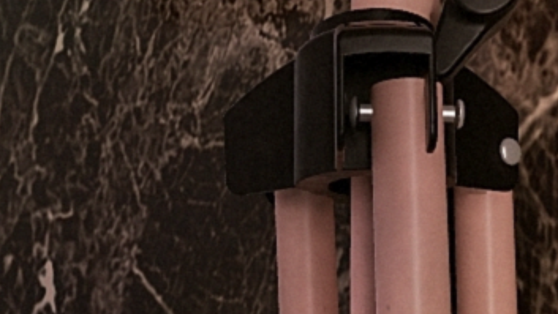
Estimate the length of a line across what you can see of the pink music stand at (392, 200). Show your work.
Actual span: about 5.2 cm
Edges: (269, 200), (512, 200)
Span in pixels = 512 - 269 = 243 px
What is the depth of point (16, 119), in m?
0.312
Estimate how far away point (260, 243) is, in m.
0.225
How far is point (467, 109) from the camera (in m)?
0.157
